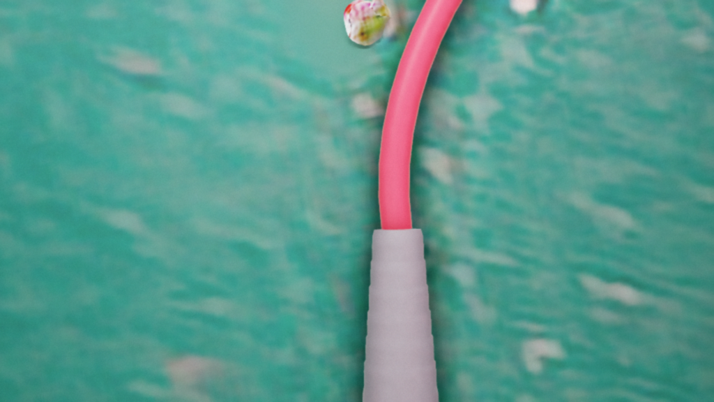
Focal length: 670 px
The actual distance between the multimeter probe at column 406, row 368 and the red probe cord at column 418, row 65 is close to 35 millimeters.
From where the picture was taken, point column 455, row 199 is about 85 millimeters away.
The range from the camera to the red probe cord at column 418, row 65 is 79 millimeters.
